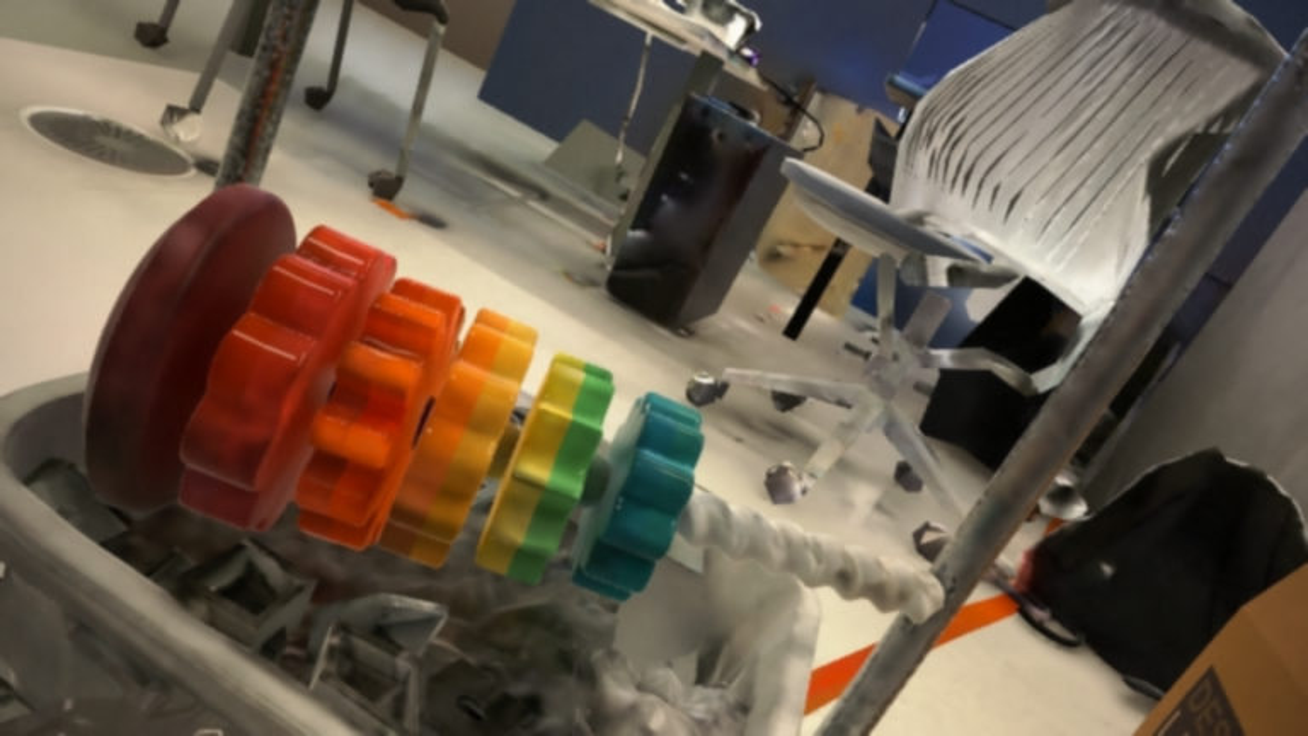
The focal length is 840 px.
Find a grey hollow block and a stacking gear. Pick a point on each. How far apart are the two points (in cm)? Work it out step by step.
Grey hollow block: pixel (222, 590), depth ≈ 31.0 cm
Stacking gear: pixel (666, 440), depth ≈ 38.2 cm
Gap in the image plane ≈ 17.3 cm
Depth gap = 38.2 - 31.0 = 7.2 cm
Total distance = √(gap in the image plane² + depth gap²) = √(17.3² + 7.2²) = 18.7 cm
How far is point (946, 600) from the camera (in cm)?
45.4
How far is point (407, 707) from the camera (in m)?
0.303
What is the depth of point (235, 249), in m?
0.346
